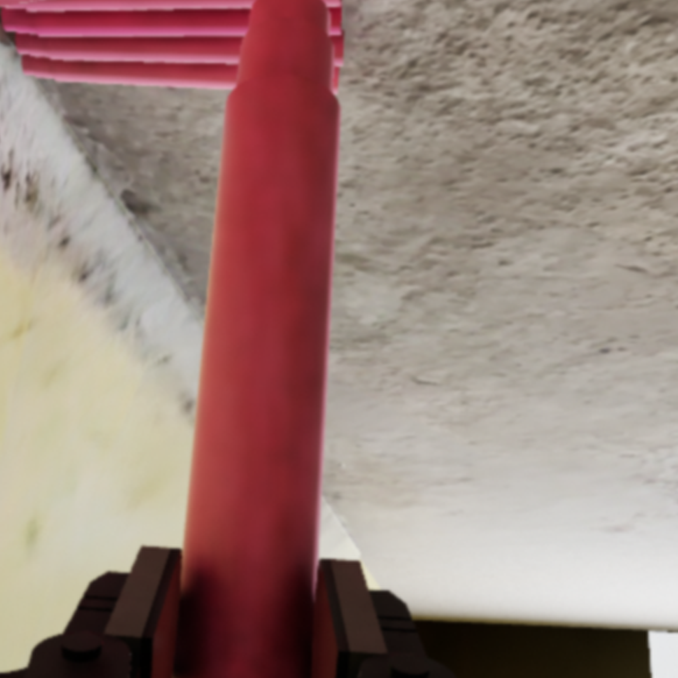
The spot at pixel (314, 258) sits 7 inches from the camera.
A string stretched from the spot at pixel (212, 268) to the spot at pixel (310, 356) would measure 1 inch.
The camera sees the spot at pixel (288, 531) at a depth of 6 inches.
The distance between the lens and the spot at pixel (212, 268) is 7 inches.
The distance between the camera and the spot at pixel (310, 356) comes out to 7 inches.
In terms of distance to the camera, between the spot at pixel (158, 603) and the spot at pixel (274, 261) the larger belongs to the spot at pixel (274, 261).
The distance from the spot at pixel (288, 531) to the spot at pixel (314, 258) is 2 inches.
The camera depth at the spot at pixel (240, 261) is 7 inches.
